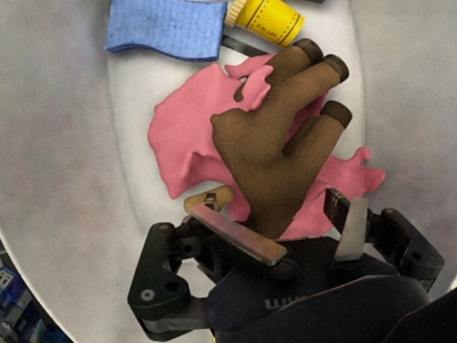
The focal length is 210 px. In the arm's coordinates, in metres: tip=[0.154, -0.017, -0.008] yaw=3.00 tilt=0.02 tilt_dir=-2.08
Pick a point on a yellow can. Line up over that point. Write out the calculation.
Yellow can: at (258, 21)
Where the gripper would land: (266, 185)
Gap right in the picture ≈ -0.003 m
Gap up in the picture ≈ 0.144 m
Picture right, in the arm's axes = (cos(yaw), sin(yaw)) = (cos(3.00), sin(3.00)) = (-0.990, 0.141)
Picture up, in the arm's axes = (-sin(yaw), cos(yaw)) = (-0.141, -0.990)
Move = gap right × picture right + gap up × picture up = -0.003 × (-0.990, 0.141) + 0.144 × (-0.141, -0.990) = (-0.017, -0.143) m
Goal = tip + move = (0.154, -0.017) + (-0.017, -0.143) = (0.137, -0.160) m
Length of the move = √((-0.017)² + (-0.143)²) = 0.144 m
Lined up already (within 0.02 m)? 0.144 ≥ 0.02, so no
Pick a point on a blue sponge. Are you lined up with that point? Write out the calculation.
Blue sponge: at (182, 37)
Where the gripper would land: (266, 185)
Gap right in the picture ≈ -0.068 m
Gap up in the picture ≈ 0.138 m
Picture right, in the arm's axes = (cos(yaw), sin(yaw)) = (cos(3.00), sin(3.00)) = (-0.990, 0.141)
Picture up, in the arm's axes = (-sin(yaw), cos(yaw)) = (-0.141, -0.990)
Move = gap right × picture right + gap up × picture up = -0.068 × (-0.990, 0.141) + 0.138 × (-0.141, -0.990) = (0.048, -0.146) m
Goal = tip + move = (0.154, -0.017) + (0.048, -0.146) = (0.202, -0.163) m
Length of the move = √(0.048² + (-0.146)²) = 0.154 m
Lined up (within 0.02 m)? 0.154 ≥ 0.02, so no
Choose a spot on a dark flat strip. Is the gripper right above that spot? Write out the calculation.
Dark flat strip: at (244, 49)
Where the gripper would land: (266, 185)
Gap right in the picture ≈ -0.014 m
Gap up in the picture ≈ 0.127 m
Picture right, in the arm's axes = (cos(yaw), sin(yaw)) = (cos(3.00), sin(3.00)) = (-0.990, 0.141)
Picture up, in the arm's axes = (-sin(yaw), cos(yaw)) = (-0.141, -0.990)
Move = gap right × picture right + gap up × picture up = -0.014 × (-0.990, 0.141) + 0.127 × (-0.141, -0.990) = (-0.004, -0.128) m
Goal = tip + move = (0.154, -0.017) + (-0.004, -0.128) = (0.150, -0.145) m
Length of the move = √((-0.004)² + (-0.128)²) = 0.128 m
Lined up (within 0.02 m)? 0.128 ≥ 0.02, so no
